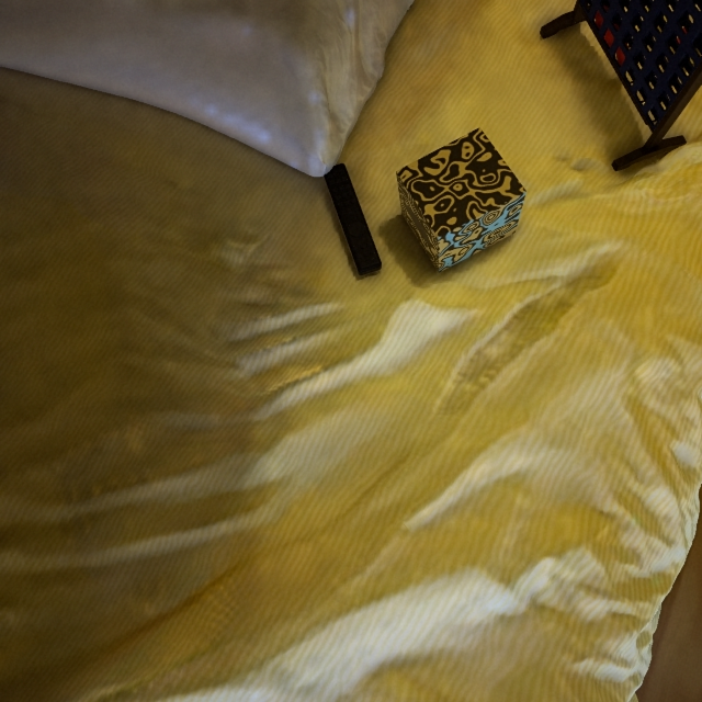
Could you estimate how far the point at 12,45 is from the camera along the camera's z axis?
2.769 feet

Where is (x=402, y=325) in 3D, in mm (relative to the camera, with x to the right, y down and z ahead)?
(70, -35, 737)

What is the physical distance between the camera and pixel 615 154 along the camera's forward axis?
0.817 m

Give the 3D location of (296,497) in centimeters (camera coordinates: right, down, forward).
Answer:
(-7.0, 18.8, 69.2)

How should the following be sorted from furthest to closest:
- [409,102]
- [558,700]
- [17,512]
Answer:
[409,102] > [17,512] > [558,700]

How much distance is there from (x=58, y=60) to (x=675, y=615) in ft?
5.769

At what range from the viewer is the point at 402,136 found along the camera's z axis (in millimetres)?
847

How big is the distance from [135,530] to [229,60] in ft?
2.070

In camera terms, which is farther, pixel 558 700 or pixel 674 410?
pixel 674 410

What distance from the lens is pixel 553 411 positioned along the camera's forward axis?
683mm

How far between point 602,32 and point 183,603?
969 mm

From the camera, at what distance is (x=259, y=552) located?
649 mm

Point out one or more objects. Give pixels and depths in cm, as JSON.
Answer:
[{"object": "patterned cube box", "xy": [470, 210], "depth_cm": 68.1}, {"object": "black remote", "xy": [353, 212], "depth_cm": 78.3}]

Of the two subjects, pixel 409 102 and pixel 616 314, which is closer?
pixel 616 314

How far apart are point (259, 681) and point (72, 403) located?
0.413 m

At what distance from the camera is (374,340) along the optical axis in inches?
28.42

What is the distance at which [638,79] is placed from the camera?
2.469ft

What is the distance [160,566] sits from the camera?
2.159 ft
